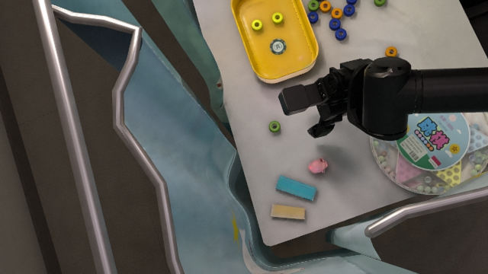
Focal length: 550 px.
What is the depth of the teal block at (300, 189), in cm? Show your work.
Physical size ~ 9.2 cm
Opposite edges: (277, 181), (314, 194)
Size in pixels = sqrt((314 - 277)**2 + (194 - 181)**2) = 39 px
Distance = focal length * physical size / size in pixels = 550 * 9.2 / 39 = 129.7 cm
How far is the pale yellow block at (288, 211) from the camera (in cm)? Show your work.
Physical size ~ 7.8 cm
Opposite edges: (271, 210), (304, 213)
Size in pixels = sqrt((304 - 271)**2 + (213 - 210)**2) = 33 px
Distance = focal length * physical size / size in pixels = 550 * 7.8 / 33 = 130.0 cm
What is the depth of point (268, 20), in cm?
138.7
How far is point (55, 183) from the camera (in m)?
2.15
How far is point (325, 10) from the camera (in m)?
1.36
